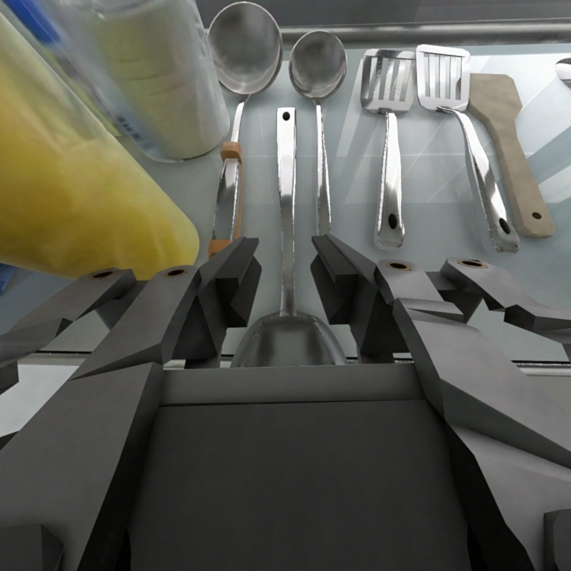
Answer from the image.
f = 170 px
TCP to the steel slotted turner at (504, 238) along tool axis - 1.9 inches
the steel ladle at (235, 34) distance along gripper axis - 11.1 inches
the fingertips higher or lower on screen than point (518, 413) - higher
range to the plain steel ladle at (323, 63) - 9.5 inches
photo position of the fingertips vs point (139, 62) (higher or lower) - lower
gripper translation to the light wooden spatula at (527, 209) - right: 10.0 inches / up: 0.7 inches / forward: 3.4 inches
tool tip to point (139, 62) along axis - 4.4 inches
